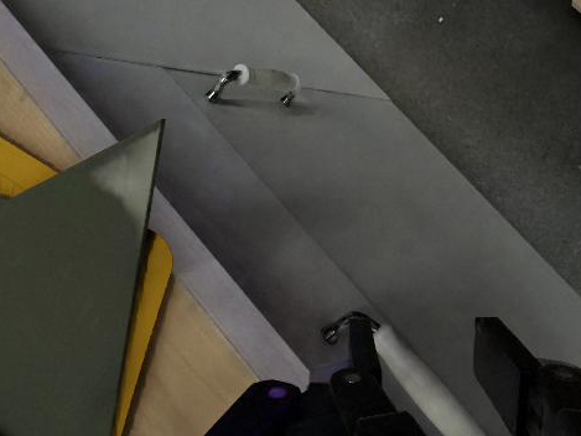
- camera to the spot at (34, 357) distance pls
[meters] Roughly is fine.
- 0.24 m
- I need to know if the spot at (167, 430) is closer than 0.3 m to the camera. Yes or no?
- Yes
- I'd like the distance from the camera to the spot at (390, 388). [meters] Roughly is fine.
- 0.28 m
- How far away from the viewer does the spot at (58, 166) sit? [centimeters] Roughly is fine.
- 23 cm
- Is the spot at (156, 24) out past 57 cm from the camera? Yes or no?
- No
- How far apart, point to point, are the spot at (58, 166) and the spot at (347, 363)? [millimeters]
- 165 mm
